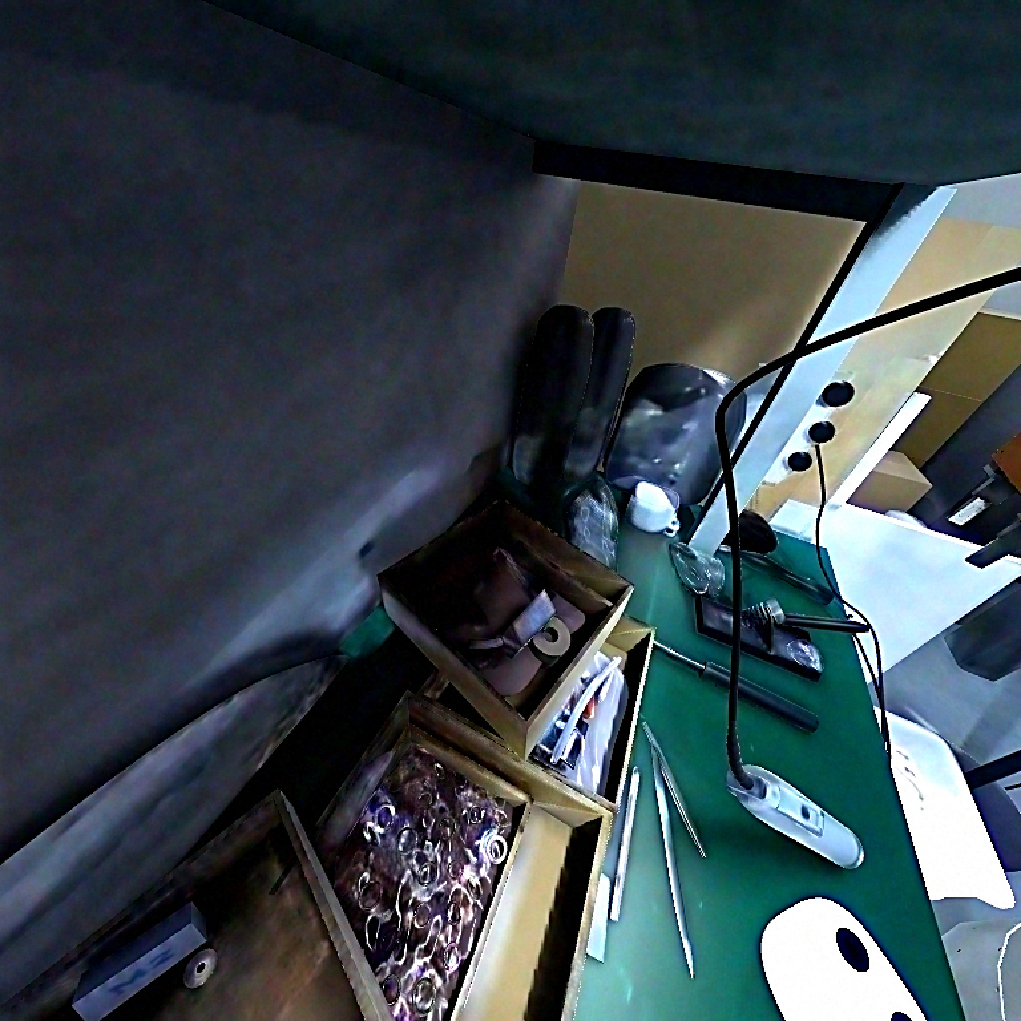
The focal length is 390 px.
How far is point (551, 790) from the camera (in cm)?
35.0
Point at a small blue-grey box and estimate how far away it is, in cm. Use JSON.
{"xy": [156, 941], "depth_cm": 22.1}
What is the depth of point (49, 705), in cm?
21.9
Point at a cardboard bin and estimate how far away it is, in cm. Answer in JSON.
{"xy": [507, 718], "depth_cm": 33.3}
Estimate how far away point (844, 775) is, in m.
0.44
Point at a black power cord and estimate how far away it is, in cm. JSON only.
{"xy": [737, 773], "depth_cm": 28.7}
